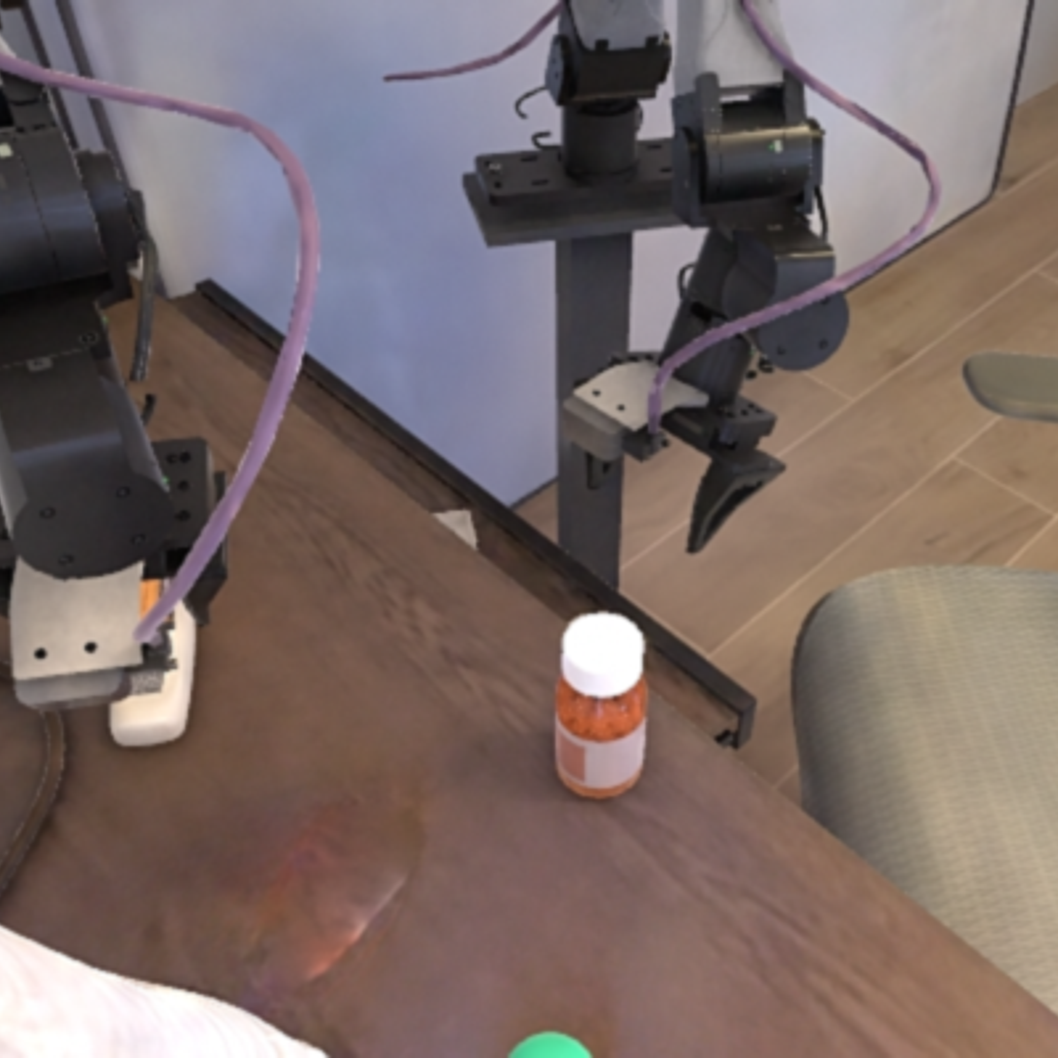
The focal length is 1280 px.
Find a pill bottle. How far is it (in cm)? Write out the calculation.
Position in the image: (593, 752)
Edges: (555, 735), (644, 735)
Size in pixels = 644 - 555 = 89 px
Real size ~ 4.6 cm
Distance from the camera = focal length * real size / size in pixels = 1280 * 4.6 / 89 = 66.2 cm
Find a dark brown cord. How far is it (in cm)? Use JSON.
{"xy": [56, 744], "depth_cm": 67.0}
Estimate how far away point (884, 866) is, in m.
1.027
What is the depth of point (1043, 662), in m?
1.162
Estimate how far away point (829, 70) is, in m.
2.006
